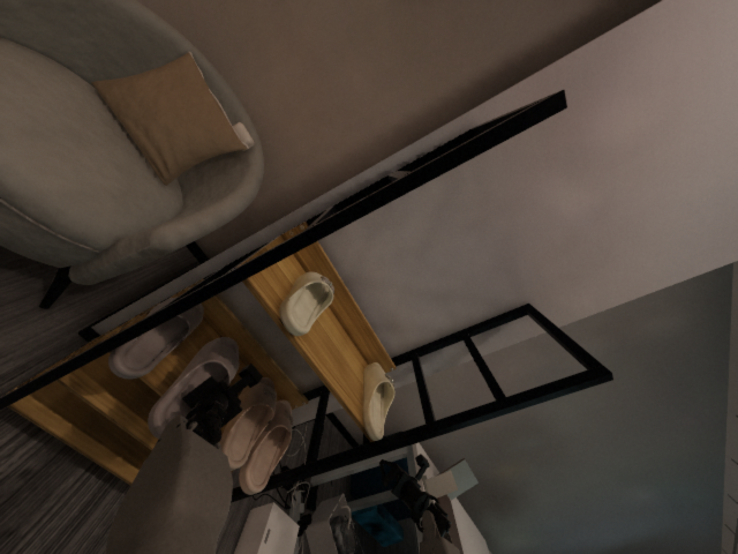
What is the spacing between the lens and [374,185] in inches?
25.22

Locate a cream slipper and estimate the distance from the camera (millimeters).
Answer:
(300, 311), 550 millimeters

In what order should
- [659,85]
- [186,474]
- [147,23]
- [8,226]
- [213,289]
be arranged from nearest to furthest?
[186,474] → [213,289] → [659,85] → [8,226] → [147,23]

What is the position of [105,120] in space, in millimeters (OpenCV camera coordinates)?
(-901, -534, 839)

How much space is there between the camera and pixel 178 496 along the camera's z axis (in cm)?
27.5

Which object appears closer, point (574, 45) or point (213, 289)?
point (213, 289)

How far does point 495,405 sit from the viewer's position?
0.587 metres

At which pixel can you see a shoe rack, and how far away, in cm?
(123, 444), 76.4 cm

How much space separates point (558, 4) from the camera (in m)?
1.033

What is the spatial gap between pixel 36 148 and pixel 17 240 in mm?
252

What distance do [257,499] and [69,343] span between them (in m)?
1.028

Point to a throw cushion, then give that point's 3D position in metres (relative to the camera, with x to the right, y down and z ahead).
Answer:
[170, 92], at (-0.720, -0.666, 0.888)

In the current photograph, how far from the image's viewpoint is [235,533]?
40.98 inches

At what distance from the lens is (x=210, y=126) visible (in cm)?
95.0

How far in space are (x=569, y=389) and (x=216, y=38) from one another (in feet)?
5.942

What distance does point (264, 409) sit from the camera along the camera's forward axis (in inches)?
32.08

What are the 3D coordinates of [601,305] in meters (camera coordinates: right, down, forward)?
(0.770, 0.094, 0.813)

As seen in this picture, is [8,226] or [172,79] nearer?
[8,226]

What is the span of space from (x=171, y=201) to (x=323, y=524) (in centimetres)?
175.8

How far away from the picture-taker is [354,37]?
108.3 centimetres
